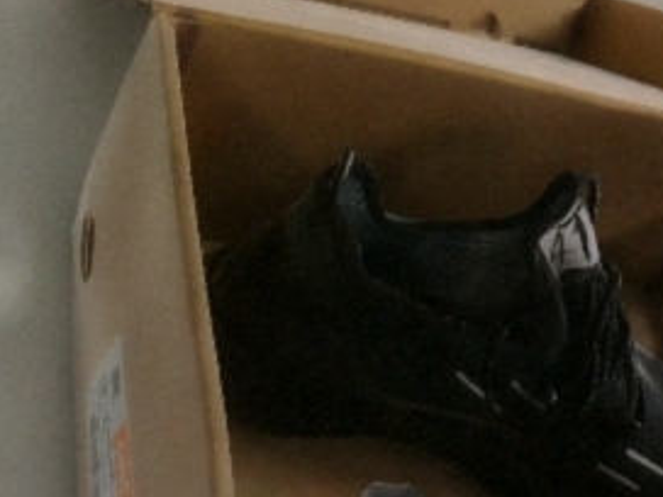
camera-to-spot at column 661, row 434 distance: 38.6 centimetres
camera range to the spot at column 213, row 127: 34.6 centimetres
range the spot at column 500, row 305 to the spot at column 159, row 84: 20.6 centimetres
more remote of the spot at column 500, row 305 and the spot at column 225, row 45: The spot at column 500, row 305
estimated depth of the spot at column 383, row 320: 32.9 centimetres
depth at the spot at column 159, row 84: 27.8 centimetres
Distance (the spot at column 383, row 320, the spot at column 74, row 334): 12.1 centimetres
